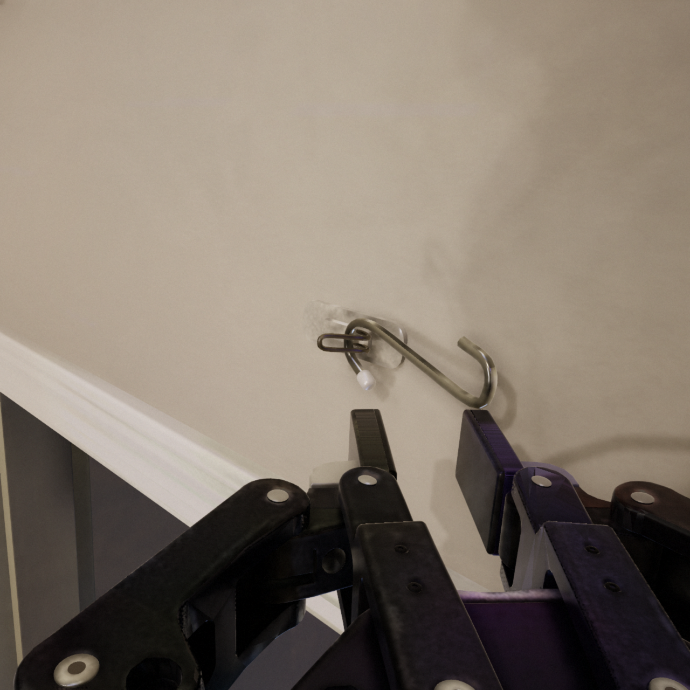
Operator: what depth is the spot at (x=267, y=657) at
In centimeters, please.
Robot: around 169.1 centimeters
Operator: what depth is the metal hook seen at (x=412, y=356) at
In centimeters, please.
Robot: around 20.3 centimeters
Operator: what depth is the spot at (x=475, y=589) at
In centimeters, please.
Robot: around 22.0 centimeters
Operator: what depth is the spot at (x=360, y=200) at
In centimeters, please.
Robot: around 23.1 centimeters
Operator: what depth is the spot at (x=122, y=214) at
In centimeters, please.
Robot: around 34.2 centimeters
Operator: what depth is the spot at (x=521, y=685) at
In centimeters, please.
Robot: around 8.0 centimeters
